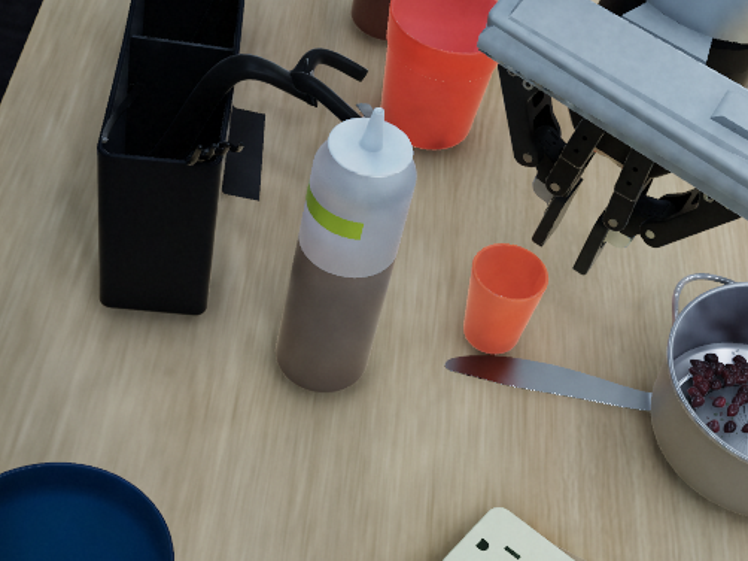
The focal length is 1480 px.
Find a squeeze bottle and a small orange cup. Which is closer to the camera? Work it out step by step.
Squeeze bottle: pixel (331, 260), depth ≈ 68.4 cm
Small orange cup: pixel (499, 272), depth ≈ 79.6 cm
Compare the depths: 68.4 < 79.6
Answer: squeeze bottle
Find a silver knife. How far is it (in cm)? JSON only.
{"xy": [566, 384], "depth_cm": 78.9}
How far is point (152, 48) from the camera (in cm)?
75.8
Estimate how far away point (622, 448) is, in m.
0.77
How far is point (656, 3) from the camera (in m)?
0.59
